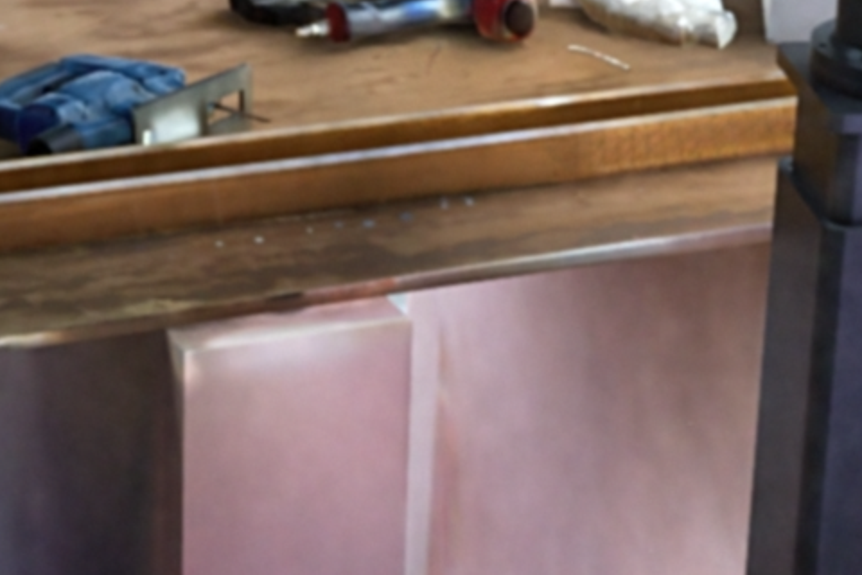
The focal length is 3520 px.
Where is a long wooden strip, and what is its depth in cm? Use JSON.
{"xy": [593, 148], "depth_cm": 300.4}
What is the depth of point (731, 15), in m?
3.369
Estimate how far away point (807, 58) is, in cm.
260.5
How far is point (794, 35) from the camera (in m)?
3.345
